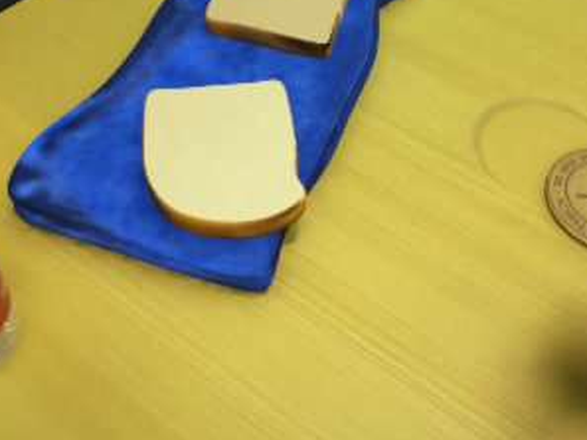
From the image, the width of the bread slice at x=224, y=192 is estimated at 9.6 cm.
Seen from the camera, the bread slice at x=224, y=192 lies at a depth of 47.2 cm.
